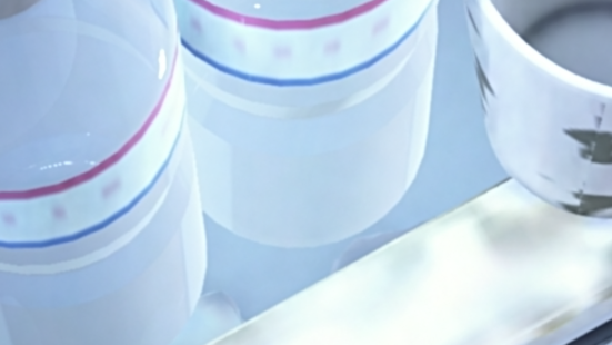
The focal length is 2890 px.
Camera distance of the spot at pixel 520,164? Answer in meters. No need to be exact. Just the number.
0.60

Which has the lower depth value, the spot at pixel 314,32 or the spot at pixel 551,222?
spot at pixel 314,32

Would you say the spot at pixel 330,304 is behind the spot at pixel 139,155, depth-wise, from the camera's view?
Yep.

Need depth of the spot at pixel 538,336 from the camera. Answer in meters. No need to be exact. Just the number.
0.61

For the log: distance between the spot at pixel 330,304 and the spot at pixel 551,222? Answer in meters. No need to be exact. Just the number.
0.05

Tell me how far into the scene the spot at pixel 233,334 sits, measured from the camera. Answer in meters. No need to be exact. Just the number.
0.61

